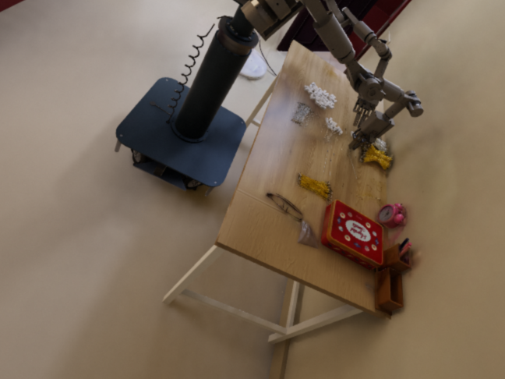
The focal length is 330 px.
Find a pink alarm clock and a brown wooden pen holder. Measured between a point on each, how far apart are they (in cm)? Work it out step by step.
Pink alarm clock: at (390, 216), depth ≈ 122.8 cm
Brown wooden pen holder: at (391, 274), depth ≈ 109.6 cm
Offset in the image plane ≈ 16.9 cm
Depth offset = 122.8 - 109.6 = 13.2 cm
Total distance = √(offset in the image plane² + depth offset²) = √(16.9² + 13.2²) = 21.4 cm
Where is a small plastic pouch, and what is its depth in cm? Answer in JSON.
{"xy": [305, 236], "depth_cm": 103.4}
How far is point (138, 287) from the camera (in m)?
1.386
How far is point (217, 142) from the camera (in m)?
1.720
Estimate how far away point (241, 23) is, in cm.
120.2
